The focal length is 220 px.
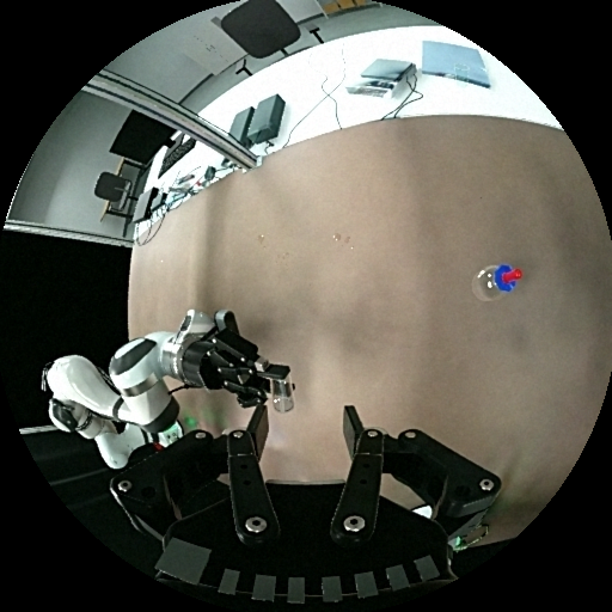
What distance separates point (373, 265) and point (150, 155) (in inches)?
62.51

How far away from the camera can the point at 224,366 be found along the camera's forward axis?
276 mm

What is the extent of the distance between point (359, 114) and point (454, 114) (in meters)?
0.256

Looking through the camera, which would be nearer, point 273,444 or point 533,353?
point 533,353

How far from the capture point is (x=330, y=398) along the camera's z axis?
17.04 inches

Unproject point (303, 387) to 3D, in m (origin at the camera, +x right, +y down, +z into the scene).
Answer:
(-0.007, 0.186, 0.465)

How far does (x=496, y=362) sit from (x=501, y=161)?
421 mm

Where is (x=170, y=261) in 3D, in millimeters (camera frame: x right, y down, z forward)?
(-575, -190, 775)

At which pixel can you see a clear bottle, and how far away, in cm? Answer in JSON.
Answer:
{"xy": [491, 281], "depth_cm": 23.4}

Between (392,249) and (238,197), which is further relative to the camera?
(238,197)

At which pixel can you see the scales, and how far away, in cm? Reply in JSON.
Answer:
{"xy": [369, 84], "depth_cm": 34.8}

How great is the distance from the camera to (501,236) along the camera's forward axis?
0.272 meters

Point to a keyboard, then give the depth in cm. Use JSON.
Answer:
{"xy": [183, 151], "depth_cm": 81.4}

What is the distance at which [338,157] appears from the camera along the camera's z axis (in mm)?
430

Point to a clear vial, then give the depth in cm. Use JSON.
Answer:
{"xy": [285, 402], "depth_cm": 21.5}

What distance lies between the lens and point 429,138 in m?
0.324

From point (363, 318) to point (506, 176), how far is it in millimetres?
452

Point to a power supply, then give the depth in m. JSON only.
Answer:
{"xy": [261, 123], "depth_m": 0.490}

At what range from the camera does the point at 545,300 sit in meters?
0.224

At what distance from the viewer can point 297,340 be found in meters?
0.474

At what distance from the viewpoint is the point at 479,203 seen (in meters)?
0.289

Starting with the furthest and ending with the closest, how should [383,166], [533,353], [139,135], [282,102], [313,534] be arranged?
[139,135]
[282,102]
[383,166]
[533,353]
[313,534]
